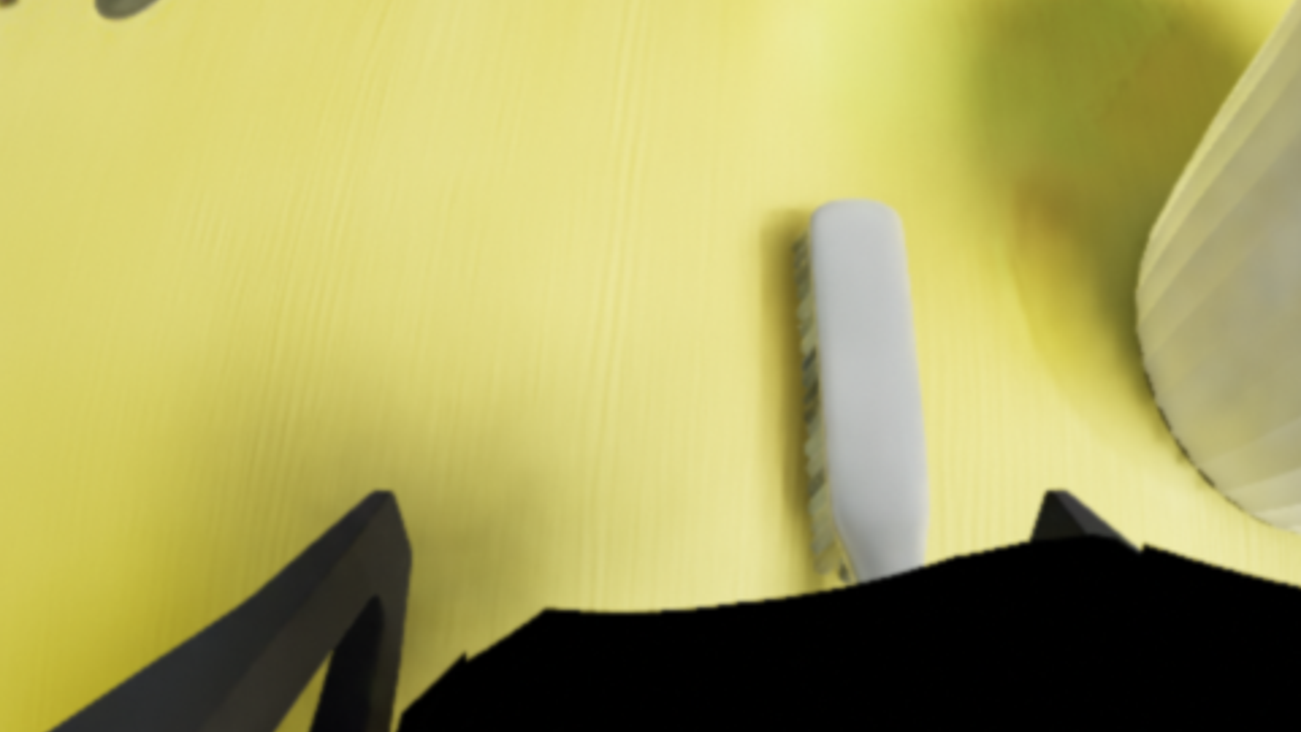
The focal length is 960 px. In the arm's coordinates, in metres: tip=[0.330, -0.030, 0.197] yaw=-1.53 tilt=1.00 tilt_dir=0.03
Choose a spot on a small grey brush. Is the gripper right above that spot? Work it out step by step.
Small grey brush: pixel (890, 530)
Spot straight below the gripper: (701, 632)
Error right in the picture ≈ 0.060 m
Error up in the picture ≈ 0.029 m
Picture right, in the arm's axes = (cos(yaw), sin(yaw)) = (cos(-1.53), sin(-1.53)) = (0.041, -0.999)
Picture up, in the arm's axes = (-sin(yaw), cos(yaw)) = (0.999, 0.041)
Move = error right × picture right + error up × picture up = 0.060 × (0.041, -0.999) + 0.029 × (0.999, 0.041) = (0.031, -0.059) m
New position = tip + move = (0.330, -0.030) + (0.031, -0.059) = (0.361, -0.089) m
Distance to move = √(0.031² + (-0.059)²) = 0.067 m
Lined up (within 0.02 m)? 0.067 ≥ 0.02, so no
